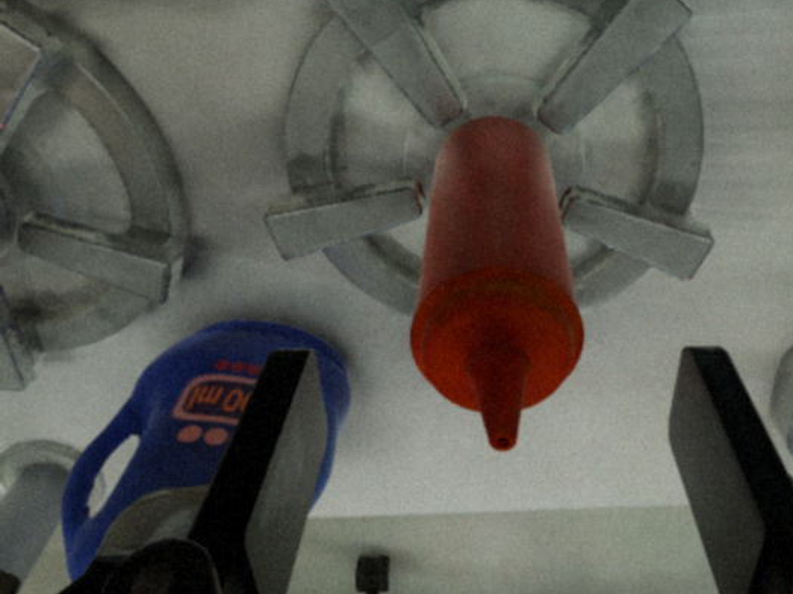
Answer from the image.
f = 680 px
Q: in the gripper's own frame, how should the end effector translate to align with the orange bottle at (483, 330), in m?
0.002 m left / 0.004 m up.
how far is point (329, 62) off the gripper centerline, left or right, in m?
0.047 m left.
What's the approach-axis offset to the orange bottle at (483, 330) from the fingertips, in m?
0.005 m.
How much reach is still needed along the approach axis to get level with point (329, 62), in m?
0.100 m.
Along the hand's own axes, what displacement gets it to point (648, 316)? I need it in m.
0.060 m right / 0.072 m down / 0.111 m forward.
